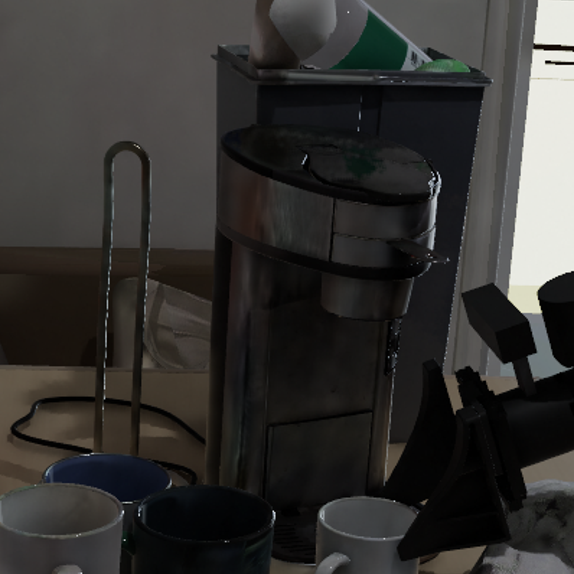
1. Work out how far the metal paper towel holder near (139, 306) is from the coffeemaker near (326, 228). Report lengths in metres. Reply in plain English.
The actual distance between the metal paper towel holder near (139, 306) and the coffeemaker near (326, 228) is close to 0.21 m.
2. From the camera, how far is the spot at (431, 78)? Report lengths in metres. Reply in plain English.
The spot at (431, 78) is at a depth of 1.46 m.
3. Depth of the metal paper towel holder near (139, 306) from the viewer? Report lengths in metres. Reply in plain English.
The metal paper towel holder near (139, 306) is at a depth of 1.37 m.
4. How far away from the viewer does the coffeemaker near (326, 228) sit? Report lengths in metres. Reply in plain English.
In camera coordinates, the coffeemaker near (326, 228) has a depth of 1.23 m.
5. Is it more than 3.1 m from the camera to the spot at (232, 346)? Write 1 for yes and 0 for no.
0
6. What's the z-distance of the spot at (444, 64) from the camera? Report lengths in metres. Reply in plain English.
The depth of the spot at (444, 64) is 1.48 m.
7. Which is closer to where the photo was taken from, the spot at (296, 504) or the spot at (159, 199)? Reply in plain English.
Of the spot at (159, 199) and the spot at (296, 504), the one nearer the lens is the spot at (296, 504).
